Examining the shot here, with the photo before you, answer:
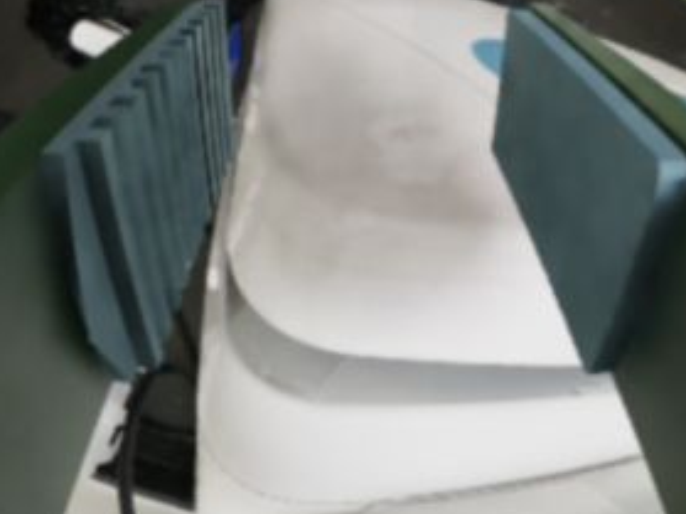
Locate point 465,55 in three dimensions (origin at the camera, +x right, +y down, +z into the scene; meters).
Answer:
(0.052, -0.084, 0.225)

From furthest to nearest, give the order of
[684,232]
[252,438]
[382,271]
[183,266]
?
[252,438] → [382,271] → [183,266] → [684,232]

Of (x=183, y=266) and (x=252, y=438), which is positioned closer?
(x=183, y=266)

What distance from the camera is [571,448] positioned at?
23.1 centimetres

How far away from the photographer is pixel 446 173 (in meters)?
0.158

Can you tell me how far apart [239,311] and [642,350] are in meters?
0.189

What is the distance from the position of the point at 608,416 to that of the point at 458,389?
0.244ft

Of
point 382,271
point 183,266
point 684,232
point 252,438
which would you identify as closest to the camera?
point 684,232

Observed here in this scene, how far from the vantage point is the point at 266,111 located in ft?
0.543

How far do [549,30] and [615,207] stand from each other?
0.030 metres

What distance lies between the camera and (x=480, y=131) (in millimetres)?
177

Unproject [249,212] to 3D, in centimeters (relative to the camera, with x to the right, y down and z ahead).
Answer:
(-2.8, -1.3, 16.8)

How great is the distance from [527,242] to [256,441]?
0.402 ft

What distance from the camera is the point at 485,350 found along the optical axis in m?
0.177

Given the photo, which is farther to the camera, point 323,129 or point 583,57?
point 323,129

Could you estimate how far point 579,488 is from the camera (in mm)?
230

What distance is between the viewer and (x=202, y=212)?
0.069 meters

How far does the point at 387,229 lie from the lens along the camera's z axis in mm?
144

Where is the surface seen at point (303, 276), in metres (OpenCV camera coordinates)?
(-0.011, 0.005, 0.156)

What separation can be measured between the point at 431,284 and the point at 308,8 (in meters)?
0.152

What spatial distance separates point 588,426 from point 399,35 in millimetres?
187

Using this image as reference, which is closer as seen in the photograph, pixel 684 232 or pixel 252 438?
pixel 684 232

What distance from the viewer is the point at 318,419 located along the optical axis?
0.640ft
